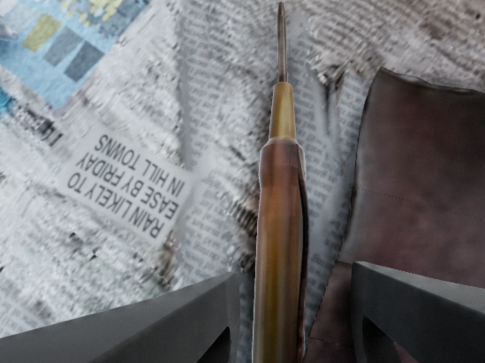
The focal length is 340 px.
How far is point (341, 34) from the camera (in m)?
0.117
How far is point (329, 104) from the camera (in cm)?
11.2
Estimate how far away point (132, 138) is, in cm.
10.9
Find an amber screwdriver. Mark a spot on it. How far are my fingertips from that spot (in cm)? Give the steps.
Where the fingertips would meet: at (294, 292), depth: about 8.6 cm
Amber screwdriver: at (276, 165), depth: about 9.2 cm
Ahead = object depth - fingertip depth = 9.2 - 8.6 = 0.6 cm
Right of the fingertips: about -0.5 cm
Down from the fingertips: about -3.2 cm
Distance = sqrt(ahead^2 + right^2 + down^2) = sqrt(0.6^2 + (-0.5)^2 + (-3.2)^2) = 3.3 cm
